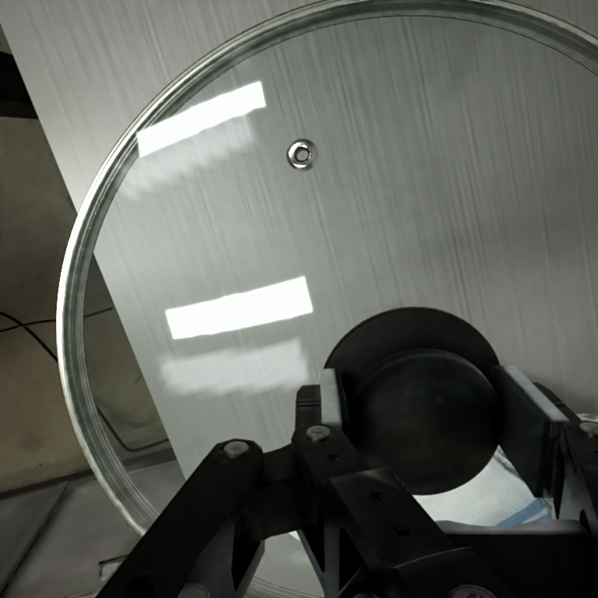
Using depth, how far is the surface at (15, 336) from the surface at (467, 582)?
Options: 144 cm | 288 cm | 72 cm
144 cm
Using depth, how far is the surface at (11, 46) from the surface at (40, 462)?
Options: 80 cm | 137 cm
137 cm
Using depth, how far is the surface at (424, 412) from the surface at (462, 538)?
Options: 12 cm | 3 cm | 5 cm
5 cm
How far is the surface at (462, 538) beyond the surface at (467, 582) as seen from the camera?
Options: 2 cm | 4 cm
2 cm
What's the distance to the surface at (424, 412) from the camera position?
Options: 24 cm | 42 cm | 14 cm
14 cm
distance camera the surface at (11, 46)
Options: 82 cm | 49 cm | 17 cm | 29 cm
29 cm
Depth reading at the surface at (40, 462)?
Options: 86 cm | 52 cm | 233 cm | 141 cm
141 cm
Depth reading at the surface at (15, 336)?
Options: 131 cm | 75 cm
131 cm
